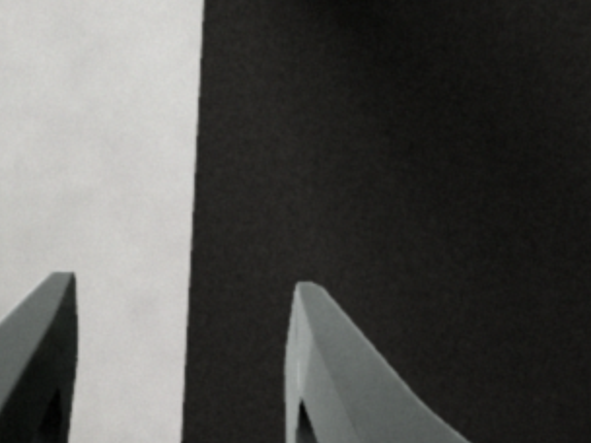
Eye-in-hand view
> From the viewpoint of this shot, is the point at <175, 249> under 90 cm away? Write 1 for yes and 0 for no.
1
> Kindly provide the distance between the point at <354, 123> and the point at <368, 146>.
1.5 cm
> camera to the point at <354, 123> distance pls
49.6 cm
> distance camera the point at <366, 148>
49.4 cm
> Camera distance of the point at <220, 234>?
49.2 cm
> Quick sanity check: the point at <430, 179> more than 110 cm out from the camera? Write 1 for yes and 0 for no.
0
